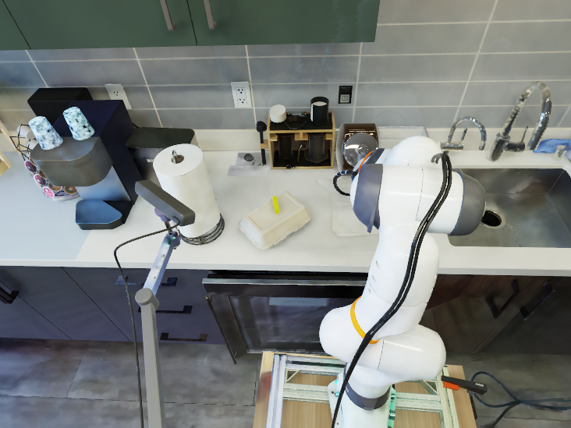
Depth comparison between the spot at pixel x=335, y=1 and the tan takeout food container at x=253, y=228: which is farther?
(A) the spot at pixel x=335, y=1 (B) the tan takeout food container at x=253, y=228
B

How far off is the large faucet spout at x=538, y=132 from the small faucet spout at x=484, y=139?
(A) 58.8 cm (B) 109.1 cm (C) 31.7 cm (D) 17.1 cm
D

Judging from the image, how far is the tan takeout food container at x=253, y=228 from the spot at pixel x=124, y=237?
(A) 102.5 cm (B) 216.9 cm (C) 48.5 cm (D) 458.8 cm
C

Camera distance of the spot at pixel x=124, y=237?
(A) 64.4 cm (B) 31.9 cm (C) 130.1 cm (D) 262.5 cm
C

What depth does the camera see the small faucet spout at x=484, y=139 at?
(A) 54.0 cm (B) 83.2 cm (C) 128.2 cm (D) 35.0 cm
C

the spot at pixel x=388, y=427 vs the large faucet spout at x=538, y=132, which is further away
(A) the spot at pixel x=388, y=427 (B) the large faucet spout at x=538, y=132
B

